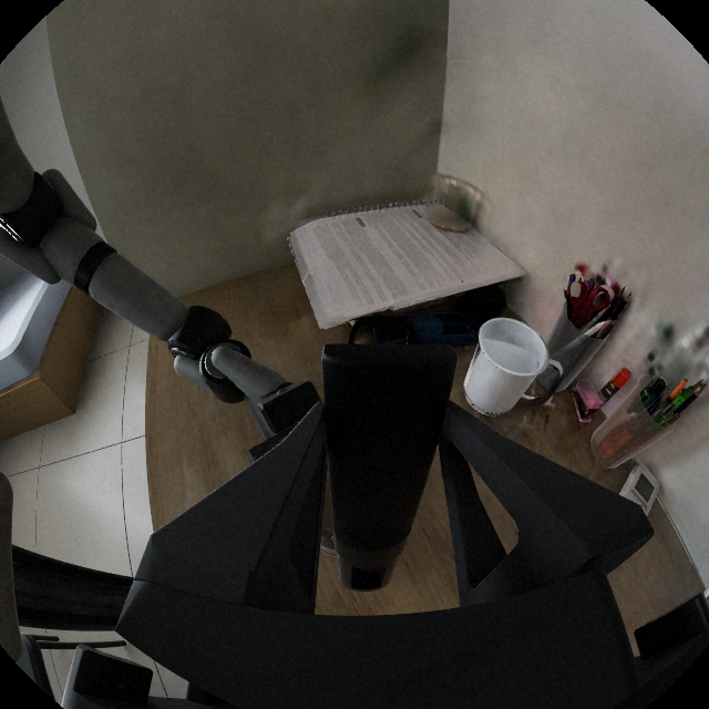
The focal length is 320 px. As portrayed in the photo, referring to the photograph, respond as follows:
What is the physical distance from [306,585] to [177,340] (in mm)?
304

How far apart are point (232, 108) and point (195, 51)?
0.113m

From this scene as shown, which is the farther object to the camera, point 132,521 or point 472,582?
point 132,521

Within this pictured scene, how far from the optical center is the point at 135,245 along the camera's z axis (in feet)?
1.391

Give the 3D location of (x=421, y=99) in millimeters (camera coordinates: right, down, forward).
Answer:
(119, -453, 423)

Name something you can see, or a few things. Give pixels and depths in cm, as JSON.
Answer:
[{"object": "black block", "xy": [378, 445], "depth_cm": 10.4}, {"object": "white spiral booklet", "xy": [437, 246], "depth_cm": 45.1}, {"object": "white mug", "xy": [511, 358], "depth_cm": 37.1}, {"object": "printed sheets", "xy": [311, 291], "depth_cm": 40.4}, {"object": "clear pen cup", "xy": [613, 451], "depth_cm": 28.1}]

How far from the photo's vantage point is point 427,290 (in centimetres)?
38.4

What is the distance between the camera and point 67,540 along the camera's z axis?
2.512 feet

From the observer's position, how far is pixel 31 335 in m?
0.926

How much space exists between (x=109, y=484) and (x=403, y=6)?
171.0cm

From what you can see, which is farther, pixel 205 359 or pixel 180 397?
pixel 180 397

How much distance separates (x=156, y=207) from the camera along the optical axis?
0.399 meters

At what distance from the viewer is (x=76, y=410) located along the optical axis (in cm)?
118.6

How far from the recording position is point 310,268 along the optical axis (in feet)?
1.420

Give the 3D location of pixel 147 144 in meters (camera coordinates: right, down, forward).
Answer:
(-0.304, -0.309, 0.322)

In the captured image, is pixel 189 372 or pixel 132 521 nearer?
pixel 189 372

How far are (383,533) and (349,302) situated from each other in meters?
0.282

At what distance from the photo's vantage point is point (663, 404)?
211mm
